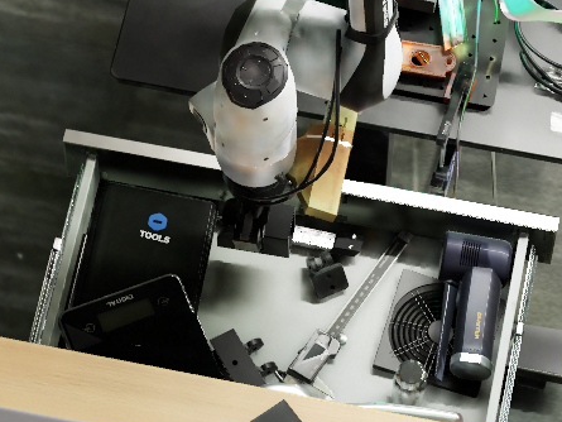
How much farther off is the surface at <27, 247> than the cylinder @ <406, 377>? 1.0 meters.
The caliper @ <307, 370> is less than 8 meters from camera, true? Yes.
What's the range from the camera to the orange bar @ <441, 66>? 3.6 meters.
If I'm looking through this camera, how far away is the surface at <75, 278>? 3.5 meters.
